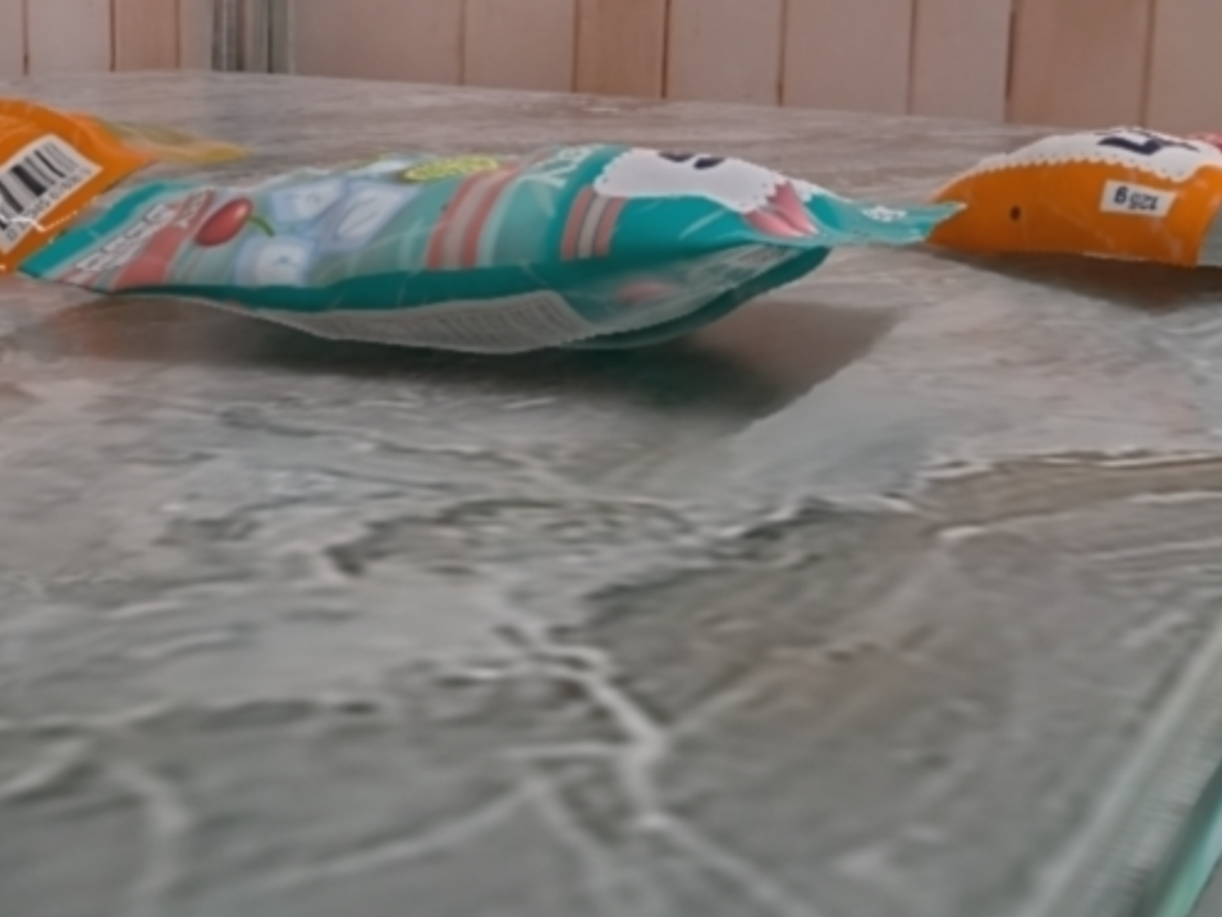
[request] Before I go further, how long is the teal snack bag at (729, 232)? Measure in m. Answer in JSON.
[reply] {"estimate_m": 0.171}
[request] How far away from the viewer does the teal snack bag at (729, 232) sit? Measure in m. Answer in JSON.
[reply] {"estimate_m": 0.329}
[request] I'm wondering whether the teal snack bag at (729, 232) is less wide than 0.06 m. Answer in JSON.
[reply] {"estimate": true}
